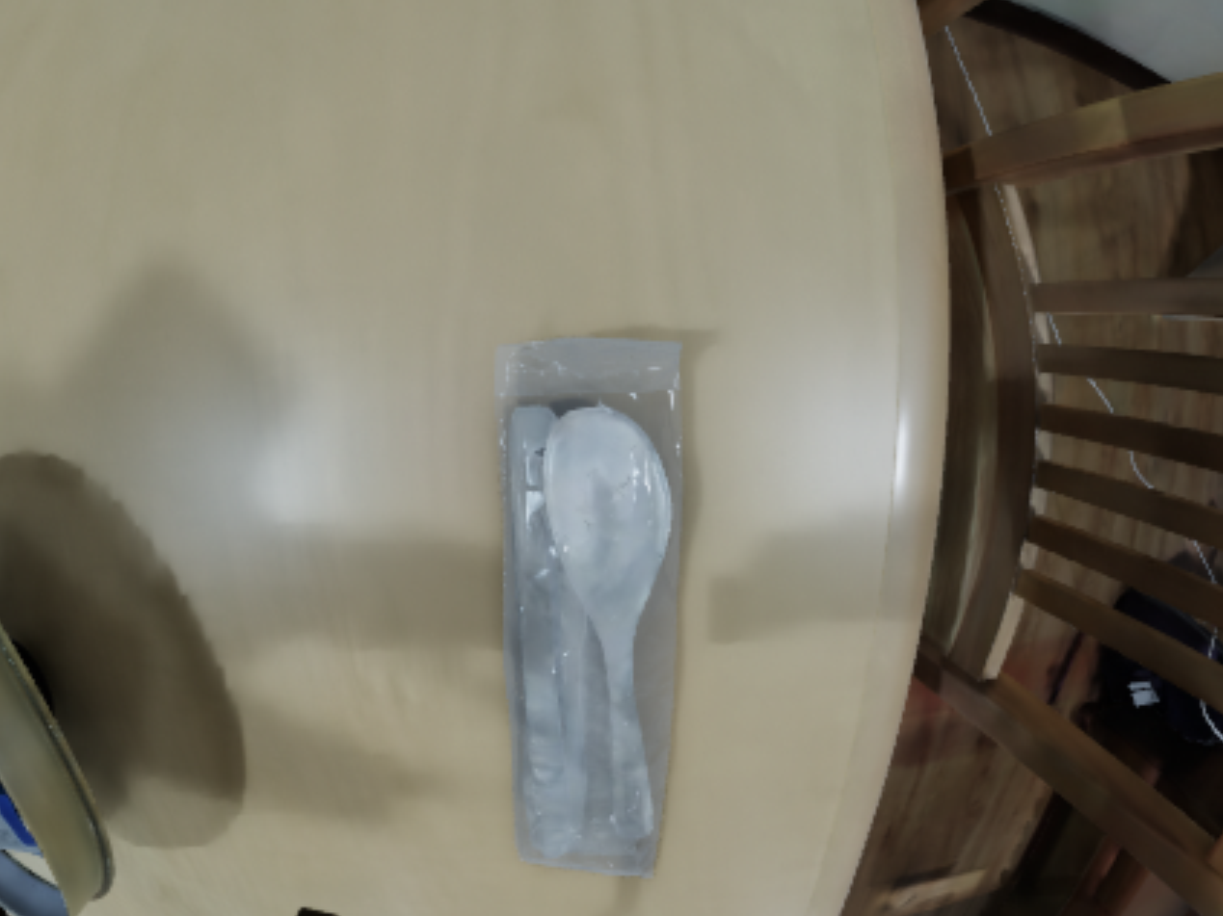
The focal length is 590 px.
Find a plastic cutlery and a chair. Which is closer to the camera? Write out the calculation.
Plastic cutlery: at (573, 694), depth ≈ 17.0 cm
Chair: at (990, 440), depth ≈ 42.1 cm
Comparison: 17.0 < 42.1
Answer: plastic cutlery
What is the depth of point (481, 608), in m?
0.17
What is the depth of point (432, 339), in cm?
15.4
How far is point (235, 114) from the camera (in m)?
0.13
